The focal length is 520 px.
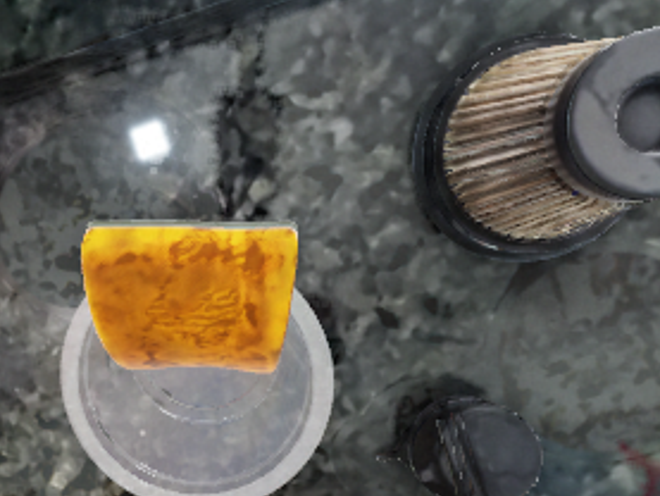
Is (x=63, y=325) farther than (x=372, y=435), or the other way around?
(x=372, y=435)

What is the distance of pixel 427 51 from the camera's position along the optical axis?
0.851 ft

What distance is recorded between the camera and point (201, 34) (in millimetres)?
244

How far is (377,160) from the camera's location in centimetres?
25.8

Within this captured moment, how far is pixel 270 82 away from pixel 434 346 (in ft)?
0.478

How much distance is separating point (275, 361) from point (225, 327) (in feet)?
0.099

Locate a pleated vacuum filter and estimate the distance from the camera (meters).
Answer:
(549,108), 0.198 meters

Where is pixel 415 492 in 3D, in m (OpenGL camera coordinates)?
(0.037, -0.122, -0.269)

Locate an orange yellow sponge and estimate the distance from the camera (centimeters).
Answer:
(163, 268), 17.3 centimeters

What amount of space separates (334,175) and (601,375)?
5.99 inches

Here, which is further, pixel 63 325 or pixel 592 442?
pixel 592 442

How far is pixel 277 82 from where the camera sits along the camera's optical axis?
25.0 cm

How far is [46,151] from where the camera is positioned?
234 millimetres

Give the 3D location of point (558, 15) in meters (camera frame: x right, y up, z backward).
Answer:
(0.087, 0.096, -0.267)

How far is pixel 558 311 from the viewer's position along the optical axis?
0.898 feet

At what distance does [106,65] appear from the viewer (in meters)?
0.237

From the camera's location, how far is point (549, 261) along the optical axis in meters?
0.272

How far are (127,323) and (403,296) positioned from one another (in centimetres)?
13.4

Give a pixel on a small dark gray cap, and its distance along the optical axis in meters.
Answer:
(463, 454), 0.248 meters
